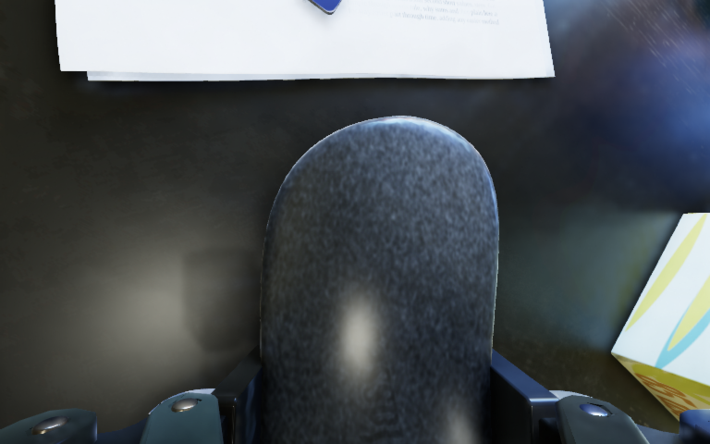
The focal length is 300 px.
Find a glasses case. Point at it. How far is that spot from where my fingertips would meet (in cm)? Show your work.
Where the fingertips would meet: pixel (372, 370), depth ~ 10.6 cm
Glasses case: pixel (344, 323), depth ~ 8.0 cm
Ahead = object depth - fingertip depth = 8.0 - 10.6 = -2.6 cm
Right of the fingertips ~ -0.9 cm
Down from the fingertips ~ -2.5 cm
Straight-line distance = sqrt(ahead**2 + right**2 + down**2) = sqrt((-2.6)**2 + (-0.9)**2 + (-2.5)**2) = 3.7 cm
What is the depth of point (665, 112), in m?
0.200
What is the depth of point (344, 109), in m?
0.139
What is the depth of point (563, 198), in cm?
17.3
